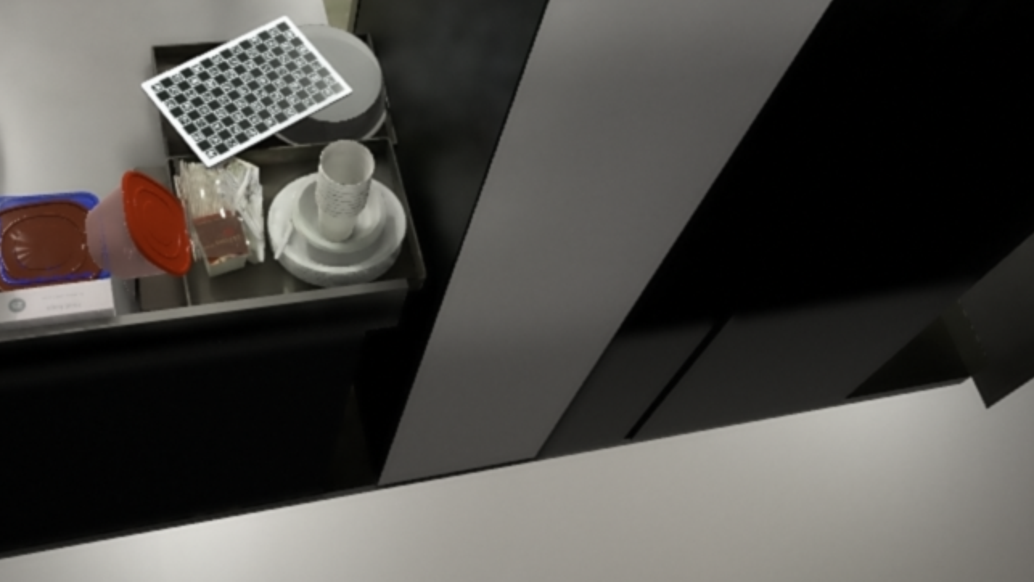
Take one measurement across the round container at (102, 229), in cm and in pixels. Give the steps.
Physical size ≈ 12.8 cm
Edge pixels: (98, 202), (134, 277)
Apparent size = √((134 − 98)² + (277 − 202)²) = 83 px
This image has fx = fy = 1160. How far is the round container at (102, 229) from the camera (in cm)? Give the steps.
Depth = focal length × physical size / apparent size = 1160 × 12.8 / 83 = 178.9 cm
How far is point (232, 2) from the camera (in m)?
2.21
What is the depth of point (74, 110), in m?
2.03
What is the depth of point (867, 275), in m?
2.34
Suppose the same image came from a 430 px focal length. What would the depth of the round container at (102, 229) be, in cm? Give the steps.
Depth = focal length × physical size / apparent size = 430 × 12.8 / 83 = 66.3 cm
